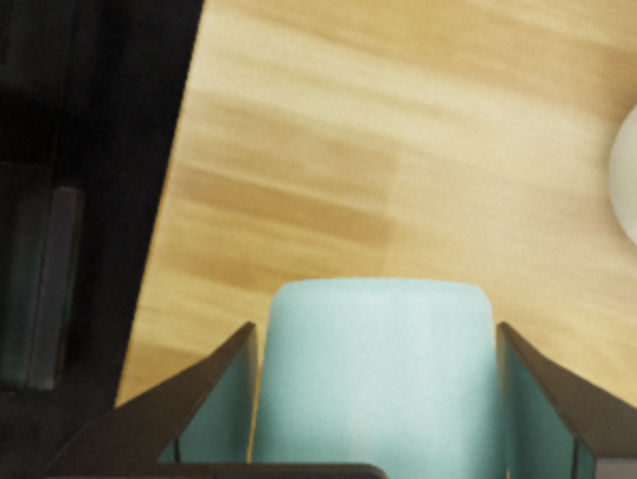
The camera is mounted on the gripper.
Which is further into the scene, the spot at (194, 428) or the spot at (476, 267)?
(1) the spot at (194, 428)
(2) the spot at (476, 267)

2

depth of the spot at (399, 222)
(1) 10.1 centimetres
(2) 27.5 centimetres
(3) 16.7 centimetres

2

What's the spatial distance between the spot at (399, 222) and the spot at (222, 79)?
(1) 4.7 centimetres
(2) 8.1 centimetres
(3) 1.6 centimetres
(4) 2.7 centimetres

2

closest to cam between the spot at (222, 79) and the spot at (299, 350)?
(1) the spot at (222, 79)
(2) the spot at (299, 350)

2

What's the range from the camera to the spot at (348, 411)?
(1) 30.3 centimetres
(2) 16.0 centimetres

2

Need depth of the spot at (508, 360) from the camera.
(1) 18.3 centimetres
(2) 37.6 centimetres

1

